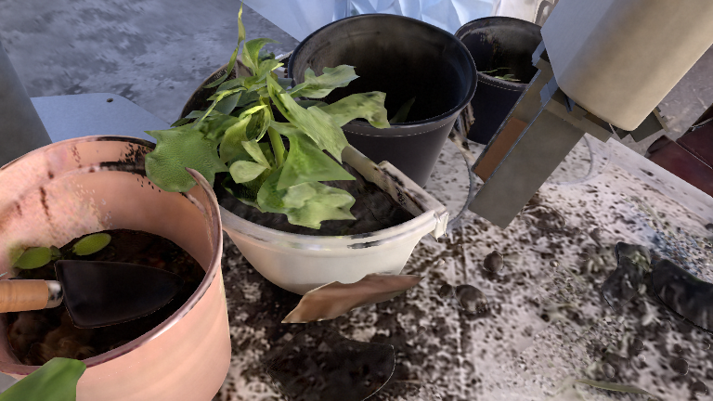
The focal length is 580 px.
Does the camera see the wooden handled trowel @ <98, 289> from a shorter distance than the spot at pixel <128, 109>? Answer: yes
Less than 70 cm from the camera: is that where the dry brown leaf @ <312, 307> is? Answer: yes
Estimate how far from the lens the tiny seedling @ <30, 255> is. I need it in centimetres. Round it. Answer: 35
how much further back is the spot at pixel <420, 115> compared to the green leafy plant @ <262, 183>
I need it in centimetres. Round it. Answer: 19
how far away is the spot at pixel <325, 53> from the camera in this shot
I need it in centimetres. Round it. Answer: 49
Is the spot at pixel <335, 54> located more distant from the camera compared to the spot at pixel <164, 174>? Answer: yes
